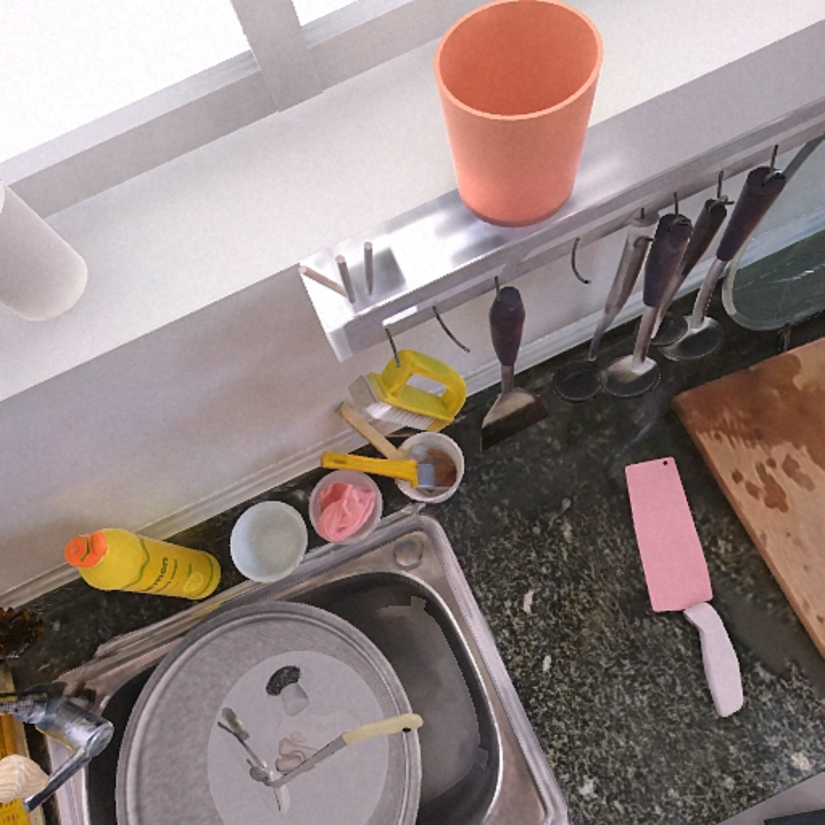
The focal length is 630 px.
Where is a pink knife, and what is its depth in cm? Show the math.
Pixel: (688, 577)
Endpoints: (651, 599), (710, 580)
Size in pixels = sqrt((710 - 651)^2 + (599 - 580)^2) = 62 px
Actual size ≈ 7.0 cm
Depth = focal length * actual size / size in pixels = 630 * 7.0 / 62 = 71.1 cm
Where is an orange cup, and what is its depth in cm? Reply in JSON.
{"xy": [514, 91], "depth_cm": 43.6}
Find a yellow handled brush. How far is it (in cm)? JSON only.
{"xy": [416, 480], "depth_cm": 74.7}
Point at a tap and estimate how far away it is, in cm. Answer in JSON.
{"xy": [81, 696], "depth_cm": 74.8}
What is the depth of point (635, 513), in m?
0.752
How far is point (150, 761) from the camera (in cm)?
74.9
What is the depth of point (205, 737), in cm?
82.3
